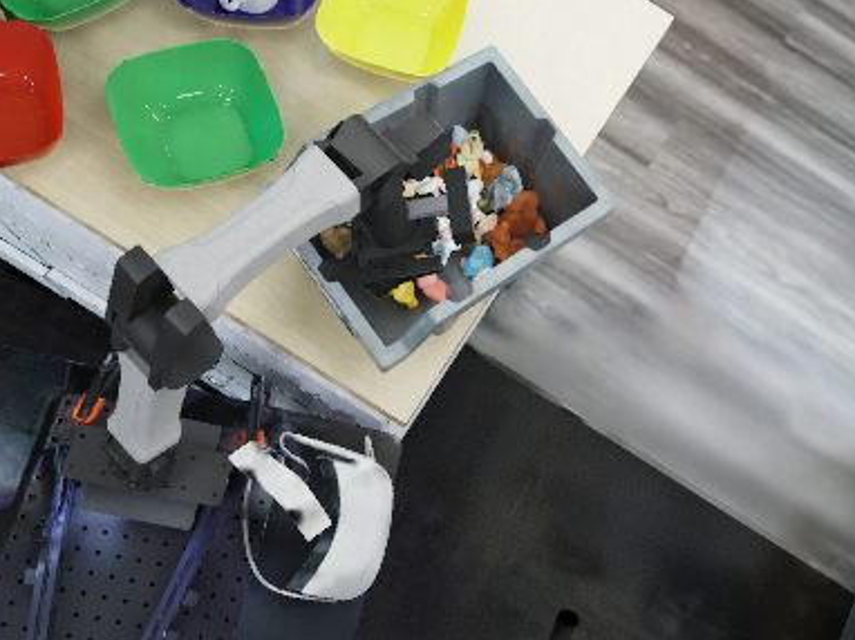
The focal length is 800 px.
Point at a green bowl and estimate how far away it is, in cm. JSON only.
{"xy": [166, 110], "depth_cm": 109.5}
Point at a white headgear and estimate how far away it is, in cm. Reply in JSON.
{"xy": [348, 484], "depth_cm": 103.8}
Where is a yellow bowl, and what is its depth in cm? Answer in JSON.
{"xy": [368, 23], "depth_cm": 120.5}
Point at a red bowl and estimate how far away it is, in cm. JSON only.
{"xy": [7, 106], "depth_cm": 105.8}
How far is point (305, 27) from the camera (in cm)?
118.7
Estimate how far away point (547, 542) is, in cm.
191.3
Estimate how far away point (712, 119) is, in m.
2.367
